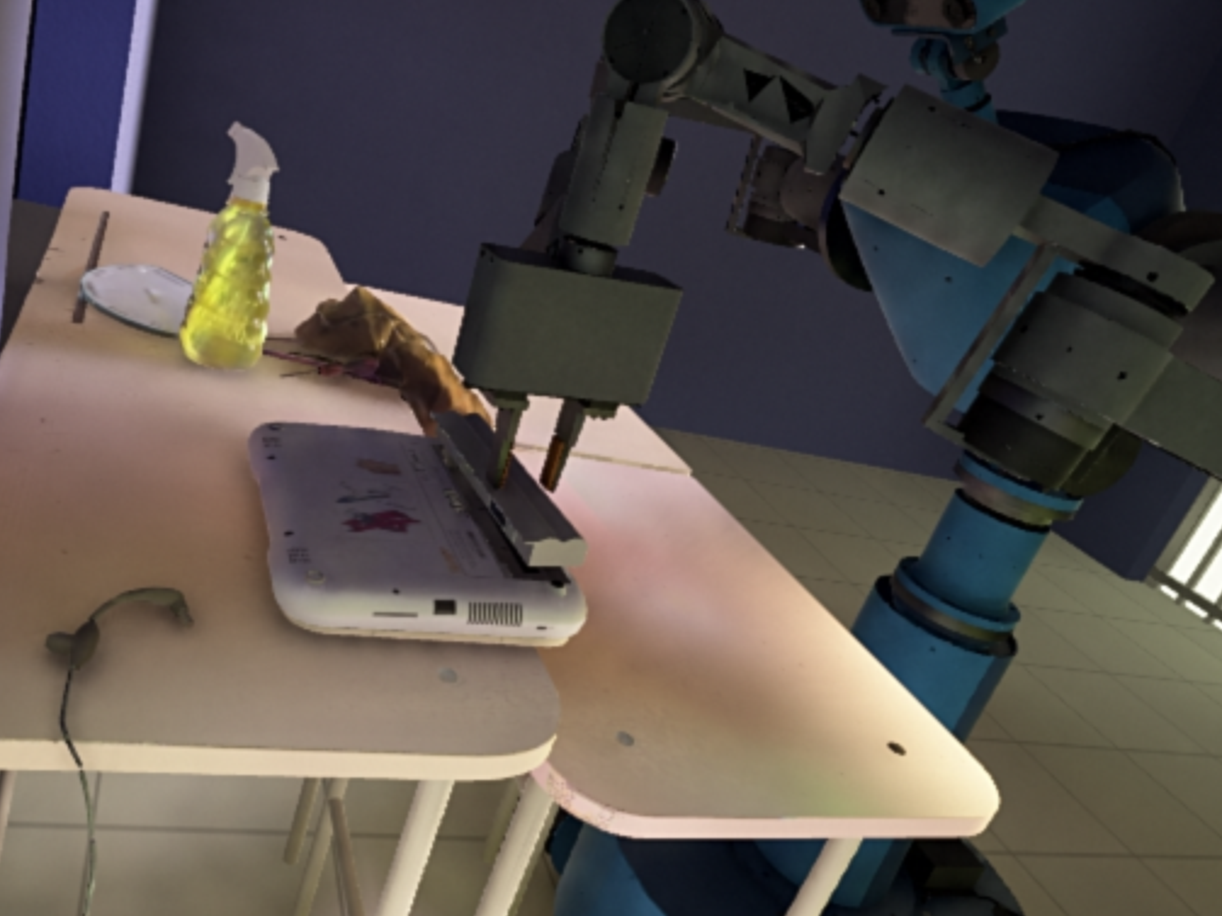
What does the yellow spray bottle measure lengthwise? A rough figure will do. 6 inches
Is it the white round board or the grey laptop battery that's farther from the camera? the white round board
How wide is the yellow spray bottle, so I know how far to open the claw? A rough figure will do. 3 inches
